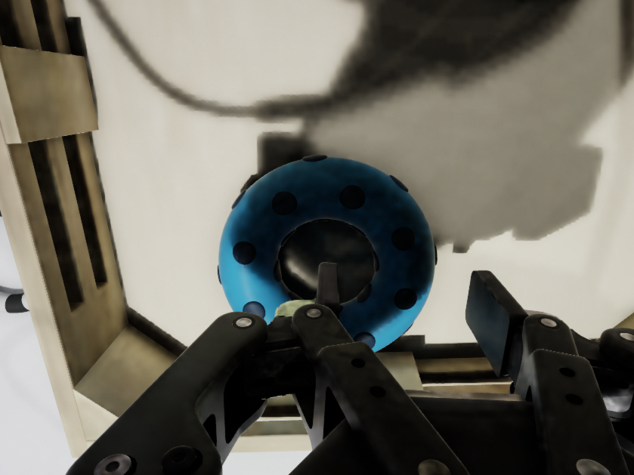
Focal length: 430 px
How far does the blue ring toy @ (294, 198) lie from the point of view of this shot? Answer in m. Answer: 0.171 m
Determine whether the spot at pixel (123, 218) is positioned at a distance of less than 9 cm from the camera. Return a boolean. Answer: false
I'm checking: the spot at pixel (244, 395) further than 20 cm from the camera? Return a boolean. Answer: false
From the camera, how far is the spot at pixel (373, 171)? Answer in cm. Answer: 17.6 cm
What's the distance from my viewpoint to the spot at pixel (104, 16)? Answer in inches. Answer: 7.0 in
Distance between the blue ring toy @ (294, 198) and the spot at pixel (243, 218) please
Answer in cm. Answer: 2.3 cm
